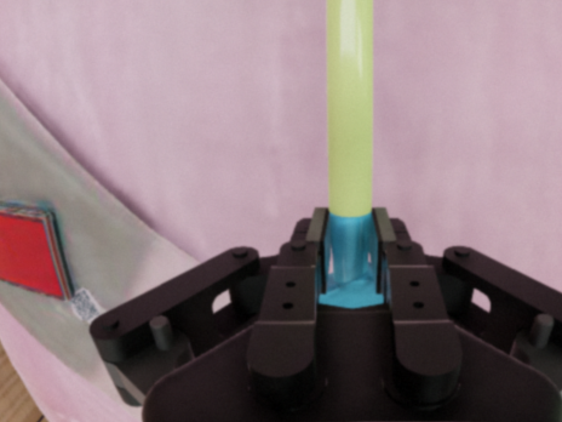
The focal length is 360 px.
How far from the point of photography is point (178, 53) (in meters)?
0.210

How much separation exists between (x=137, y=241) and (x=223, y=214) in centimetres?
7.1

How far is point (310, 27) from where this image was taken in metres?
0.190

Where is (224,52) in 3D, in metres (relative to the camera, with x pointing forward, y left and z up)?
(0.205, 0.038, 0.096)

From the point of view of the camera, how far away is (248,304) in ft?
0.376

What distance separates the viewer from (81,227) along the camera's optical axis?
25.5 cm

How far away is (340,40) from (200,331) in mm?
106

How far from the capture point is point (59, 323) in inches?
11.96

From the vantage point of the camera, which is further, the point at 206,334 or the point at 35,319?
the point at 35,319

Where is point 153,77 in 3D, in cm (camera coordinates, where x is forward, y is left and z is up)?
(21.8, 8.8, 8.6)

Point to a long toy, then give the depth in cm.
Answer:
[355,240], 14.3 cm

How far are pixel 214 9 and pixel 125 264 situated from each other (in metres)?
0.193

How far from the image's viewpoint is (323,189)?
0.223 meters

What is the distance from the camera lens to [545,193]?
19.5 cm

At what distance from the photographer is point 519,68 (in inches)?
6.79

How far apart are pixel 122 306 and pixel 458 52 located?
20.9 centimetres

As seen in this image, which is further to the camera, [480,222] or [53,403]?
[53,403]

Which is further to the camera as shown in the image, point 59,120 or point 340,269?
point 59,120
